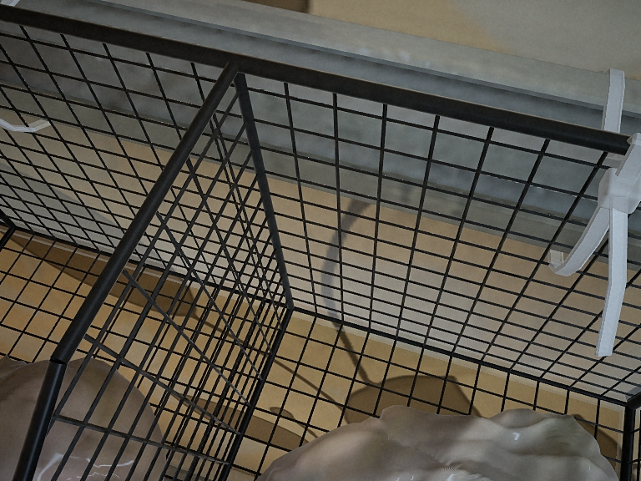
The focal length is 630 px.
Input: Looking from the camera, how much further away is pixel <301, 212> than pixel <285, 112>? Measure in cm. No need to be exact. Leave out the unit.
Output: 2
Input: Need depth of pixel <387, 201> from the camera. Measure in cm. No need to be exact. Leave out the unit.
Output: 14
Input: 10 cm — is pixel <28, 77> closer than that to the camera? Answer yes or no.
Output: no
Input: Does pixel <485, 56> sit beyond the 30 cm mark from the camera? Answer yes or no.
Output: no
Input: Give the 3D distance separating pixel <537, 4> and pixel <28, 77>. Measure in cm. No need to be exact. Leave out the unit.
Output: 13
